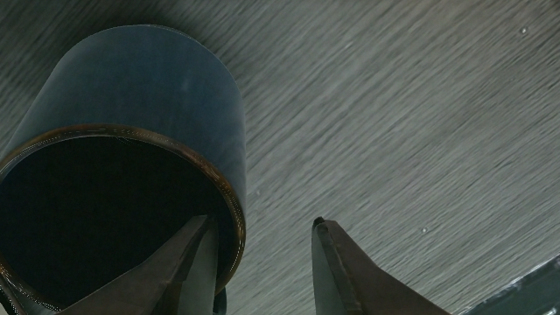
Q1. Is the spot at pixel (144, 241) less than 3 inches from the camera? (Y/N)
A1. N

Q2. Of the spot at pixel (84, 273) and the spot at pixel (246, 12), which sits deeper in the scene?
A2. the spot at pixel (246, 12)

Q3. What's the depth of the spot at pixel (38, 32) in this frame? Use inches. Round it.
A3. approximately 8 inches

